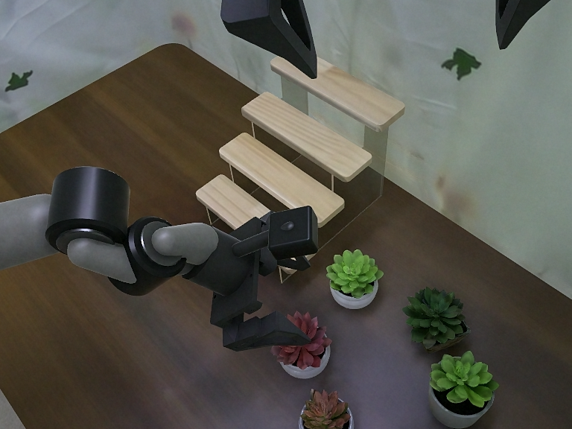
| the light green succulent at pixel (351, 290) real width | 0.070 m |
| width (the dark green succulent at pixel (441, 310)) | 0.063 m |
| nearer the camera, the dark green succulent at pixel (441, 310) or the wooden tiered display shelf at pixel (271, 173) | the dark green succulent |
